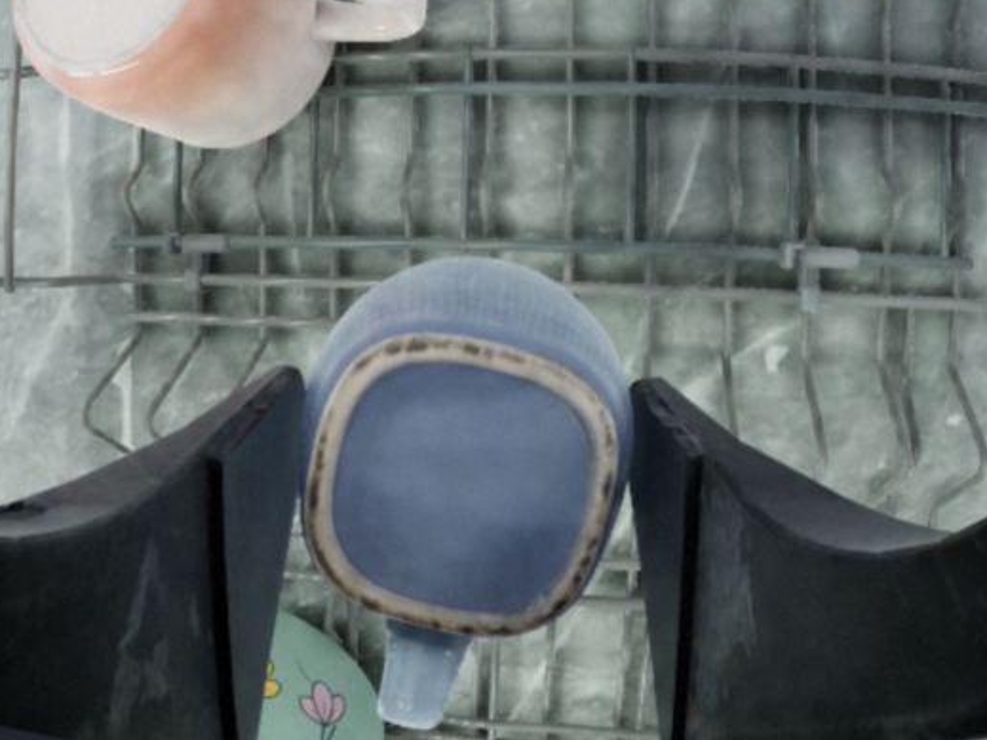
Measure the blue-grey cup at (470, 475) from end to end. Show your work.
Physical size: about 5.0 cm
Edges: (306, 547), (631, 406)
Apparent size = sqrt((631 - 306)^2 + (547 - 406)^2) = 354 px
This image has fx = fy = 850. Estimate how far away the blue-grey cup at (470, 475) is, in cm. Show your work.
Distance from the camera = focal length * physical size / apparent size = 850 * 5.0 / 354 = 12.0 cm
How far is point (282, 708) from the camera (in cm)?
27.8
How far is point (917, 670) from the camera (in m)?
0.050
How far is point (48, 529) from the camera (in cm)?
6.9
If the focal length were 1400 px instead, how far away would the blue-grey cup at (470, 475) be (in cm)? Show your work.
Distance from the camera = focal length * physical size / apparent size = 1400 * 5.0 / 354 = 19.8 cm
